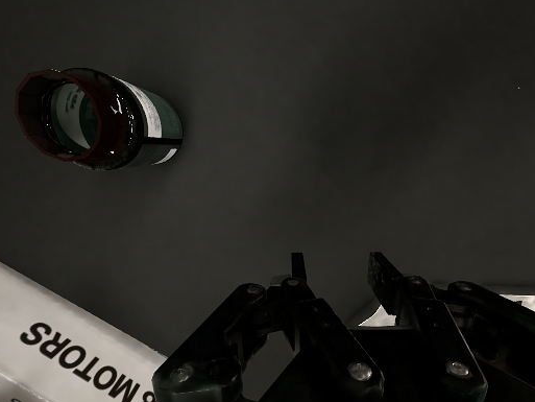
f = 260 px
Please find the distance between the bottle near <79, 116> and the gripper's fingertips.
22.5cm
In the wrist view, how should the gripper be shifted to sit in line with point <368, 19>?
4.1cm right; 18.1cm up
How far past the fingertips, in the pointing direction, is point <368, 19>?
11.8cm
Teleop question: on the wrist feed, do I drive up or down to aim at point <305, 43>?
up
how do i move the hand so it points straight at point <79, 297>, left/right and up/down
28.1cm left; 9.9cm down
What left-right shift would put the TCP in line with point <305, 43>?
1.4cm left
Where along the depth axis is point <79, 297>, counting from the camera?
31.4cm
